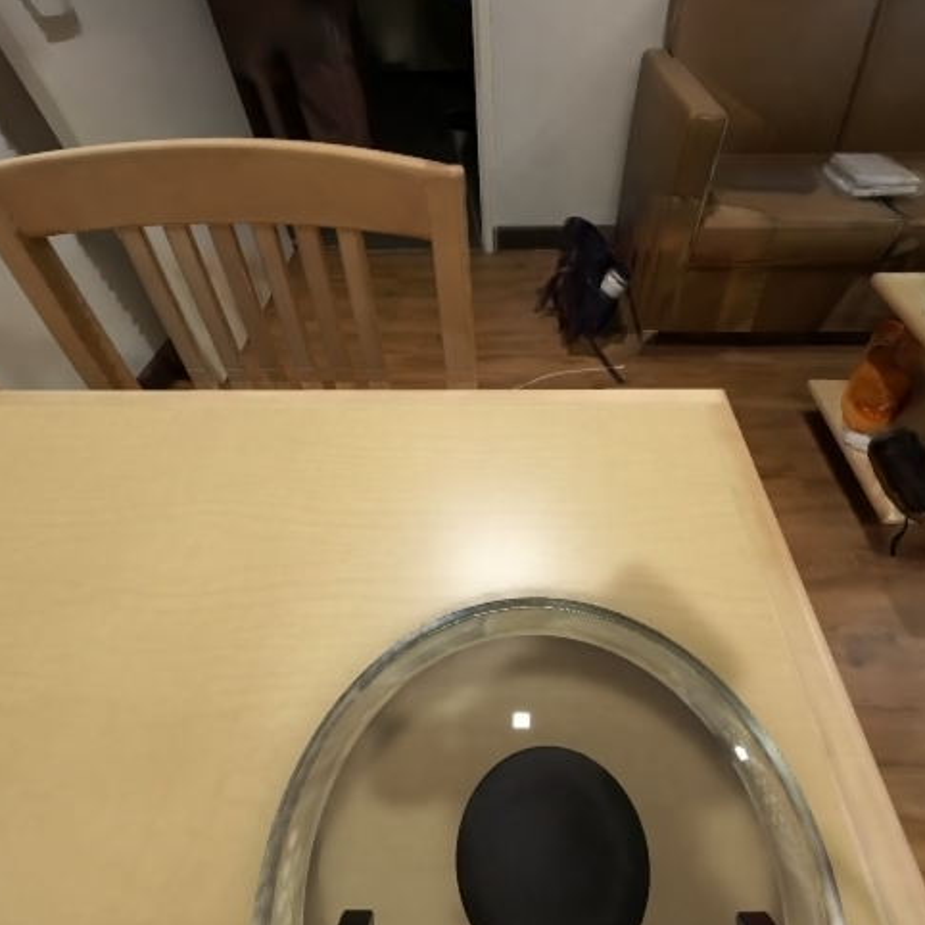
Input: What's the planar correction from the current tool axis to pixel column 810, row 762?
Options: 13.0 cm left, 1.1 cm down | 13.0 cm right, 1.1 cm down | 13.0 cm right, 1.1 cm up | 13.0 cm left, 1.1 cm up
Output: 13.0 cm right, 1.1 cm down
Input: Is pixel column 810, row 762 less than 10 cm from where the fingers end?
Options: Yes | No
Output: No
